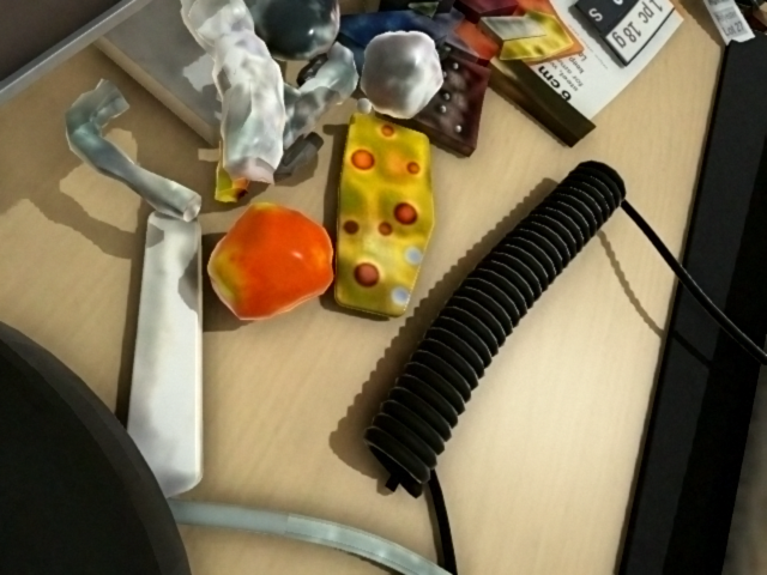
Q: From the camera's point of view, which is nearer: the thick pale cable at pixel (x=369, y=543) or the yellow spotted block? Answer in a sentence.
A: Between the thick pale cable at pixel (x=369, y=543) and the yellow spotted block, the one closer to the camera is the thick pale cable.
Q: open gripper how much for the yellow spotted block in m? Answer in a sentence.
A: The breadth of the yellow spotted block is about 0.039 metres.
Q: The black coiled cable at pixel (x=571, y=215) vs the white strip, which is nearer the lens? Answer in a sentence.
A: In the comparison between the black coiled cable at pixel (x=571, y=215) and the white strip, the closer to the camera is the white strip.
